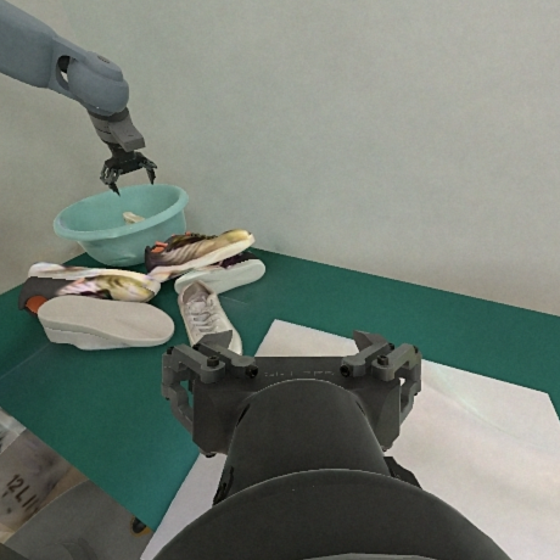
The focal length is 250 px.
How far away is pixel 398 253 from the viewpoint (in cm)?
77.0

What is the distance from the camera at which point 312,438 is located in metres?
0.061

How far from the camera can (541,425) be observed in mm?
369

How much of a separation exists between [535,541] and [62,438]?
662 mm

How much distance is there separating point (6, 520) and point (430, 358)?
4.486 feet

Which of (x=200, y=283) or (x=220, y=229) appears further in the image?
(x=220, y=229)

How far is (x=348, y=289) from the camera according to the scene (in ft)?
2.124

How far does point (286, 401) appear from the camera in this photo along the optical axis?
0.255 ft

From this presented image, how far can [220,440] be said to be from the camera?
10.2 centimetres

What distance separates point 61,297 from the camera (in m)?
0.557

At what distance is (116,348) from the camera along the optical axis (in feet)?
1.908

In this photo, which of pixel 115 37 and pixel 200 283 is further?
pixel 115 37

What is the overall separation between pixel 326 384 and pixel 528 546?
436mm

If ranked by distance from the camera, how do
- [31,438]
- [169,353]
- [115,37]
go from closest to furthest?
[169,353] → [115,37] → [31,438]

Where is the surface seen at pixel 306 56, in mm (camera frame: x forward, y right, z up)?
(556, 72, 573)

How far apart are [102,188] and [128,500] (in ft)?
3.620

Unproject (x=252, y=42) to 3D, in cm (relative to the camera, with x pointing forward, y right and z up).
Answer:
(59.3, -6.6, 63.9)

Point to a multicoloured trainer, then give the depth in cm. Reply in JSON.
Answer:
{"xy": [177, 252], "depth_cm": 63.3}
